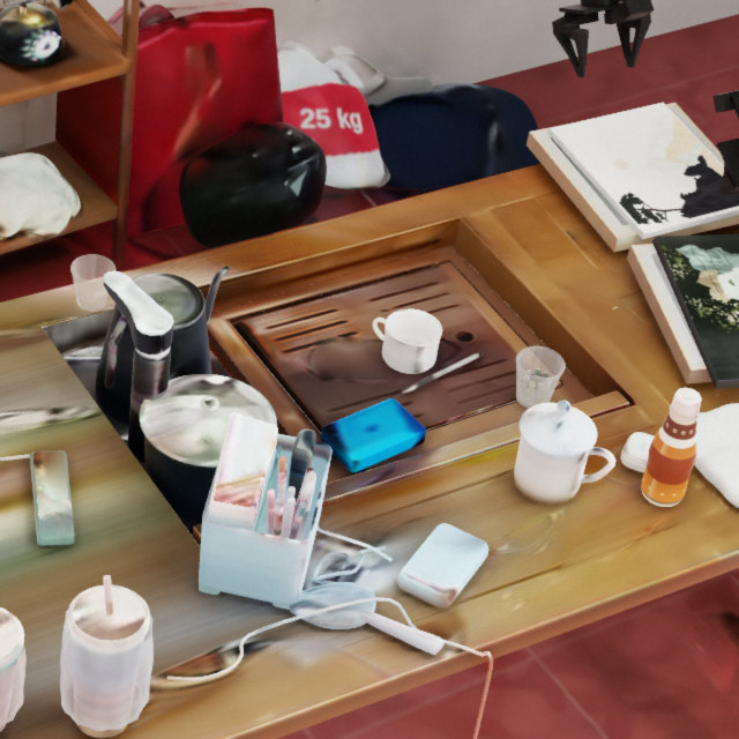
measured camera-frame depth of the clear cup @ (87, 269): 3.11 m
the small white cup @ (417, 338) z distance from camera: 3.20 m
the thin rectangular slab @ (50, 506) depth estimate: 2.80 m
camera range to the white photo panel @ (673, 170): 3.43 m
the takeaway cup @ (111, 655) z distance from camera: 2.46 m
